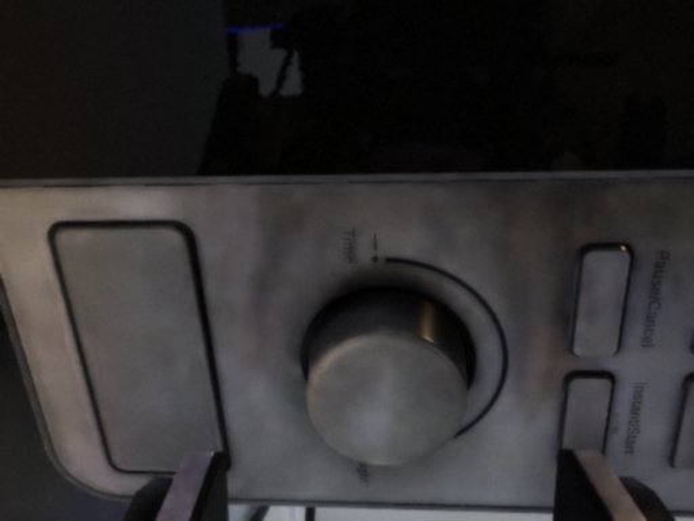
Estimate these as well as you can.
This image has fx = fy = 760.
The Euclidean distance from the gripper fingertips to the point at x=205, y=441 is 42 mm.
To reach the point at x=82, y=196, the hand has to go left.
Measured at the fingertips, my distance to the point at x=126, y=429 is 58 mm.
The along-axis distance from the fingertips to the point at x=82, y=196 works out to 9 mm.
